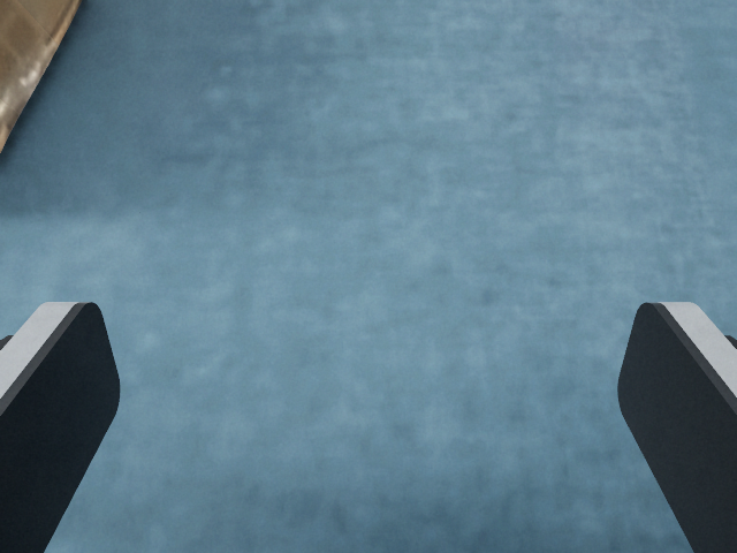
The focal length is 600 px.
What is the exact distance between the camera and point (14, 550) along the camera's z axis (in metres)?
0.072

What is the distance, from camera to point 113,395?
10.0 centimetres

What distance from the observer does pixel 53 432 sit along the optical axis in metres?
0.081

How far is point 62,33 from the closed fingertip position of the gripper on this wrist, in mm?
245

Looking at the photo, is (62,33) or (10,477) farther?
(62,33)

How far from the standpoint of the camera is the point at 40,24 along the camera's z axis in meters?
0.255

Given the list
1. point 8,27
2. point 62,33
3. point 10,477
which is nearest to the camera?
point 10,477

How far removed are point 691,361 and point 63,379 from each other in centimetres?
8.5

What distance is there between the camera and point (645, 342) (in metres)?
0.092

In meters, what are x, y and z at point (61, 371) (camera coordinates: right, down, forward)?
(-0.043, 0.013, 0.083)

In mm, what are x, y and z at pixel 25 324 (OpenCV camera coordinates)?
(-49, 7, 85)

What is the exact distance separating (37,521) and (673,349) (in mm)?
88

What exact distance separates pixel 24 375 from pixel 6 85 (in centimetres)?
22.0

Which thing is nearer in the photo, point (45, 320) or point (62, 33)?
point (45, 320)

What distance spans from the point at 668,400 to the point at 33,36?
27.6cm

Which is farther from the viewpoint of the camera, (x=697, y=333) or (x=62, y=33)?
(x=62, y=33)

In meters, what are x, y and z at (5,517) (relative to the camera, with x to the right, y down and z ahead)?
(-0.043, 0.028, 0.070)

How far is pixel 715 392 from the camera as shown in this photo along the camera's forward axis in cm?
7.4

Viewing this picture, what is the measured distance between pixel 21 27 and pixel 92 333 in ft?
0.701

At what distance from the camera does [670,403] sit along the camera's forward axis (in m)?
0.085

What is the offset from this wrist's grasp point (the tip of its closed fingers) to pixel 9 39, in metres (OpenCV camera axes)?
(-0.145, -0.104, 0.138)

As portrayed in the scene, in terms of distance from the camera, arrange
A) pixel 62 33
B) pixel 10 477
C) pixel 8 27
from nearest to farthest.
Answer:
1. pixel 10 477
2. pixel 8 27
3. pixel 62 33

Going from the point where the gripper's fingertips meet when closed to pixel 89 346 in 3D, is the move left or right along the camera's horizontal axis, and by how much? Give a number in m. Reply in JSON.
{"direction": "left", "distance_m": 0.043}

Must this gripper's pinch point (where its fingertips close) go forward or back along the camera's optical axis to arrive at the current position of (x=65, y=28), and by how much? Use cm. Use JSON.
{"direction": "forward", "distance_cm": 16.6}

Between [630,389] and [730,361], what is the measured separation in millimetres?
21

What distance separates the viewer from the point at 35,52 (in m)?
0.256

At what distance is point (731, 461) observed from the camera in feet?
0.231
